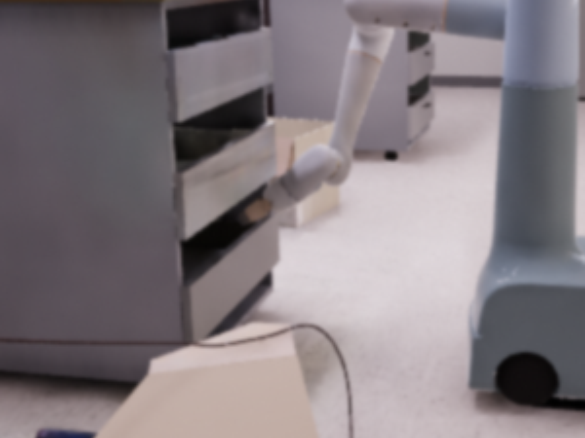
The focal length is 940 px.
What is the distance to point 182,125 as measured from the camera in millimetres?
2491

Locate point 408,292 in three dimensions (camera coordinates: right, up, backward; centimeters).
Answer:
(32.7, -20.9, -264.6)

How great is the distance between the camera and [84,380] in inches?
86.31

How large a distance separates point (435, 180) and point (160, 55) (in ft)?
7.43

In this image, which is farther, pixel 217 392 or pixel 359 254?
pixel 359 254

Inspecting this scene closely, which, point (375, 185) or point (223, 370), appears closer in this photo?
point (223, 370)

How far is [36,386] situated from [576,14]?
141.9 cm

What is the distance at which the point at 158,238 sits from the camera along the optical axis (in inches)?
76.47

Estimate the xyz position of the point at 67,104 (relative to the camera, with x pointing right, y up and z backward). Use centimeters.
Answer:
(-44.5, 22.9, -191.8)

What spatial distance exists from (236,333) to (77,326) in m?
0.55

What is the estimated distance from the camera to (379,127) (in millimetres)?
4224

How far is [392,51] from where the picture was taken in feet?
13.49

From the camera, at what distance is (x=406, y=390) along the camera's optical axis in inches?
81.30

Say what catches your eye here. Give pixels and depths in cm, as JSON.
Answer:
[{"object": "drawer", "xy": [207, 172], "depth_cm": 201.4}]

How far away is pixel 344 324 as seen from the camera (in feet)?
8.02

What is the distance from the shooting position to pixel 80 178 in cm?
195.6

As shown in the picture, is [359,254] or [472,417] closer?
[472,417]

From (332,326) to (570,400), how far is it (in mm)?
686
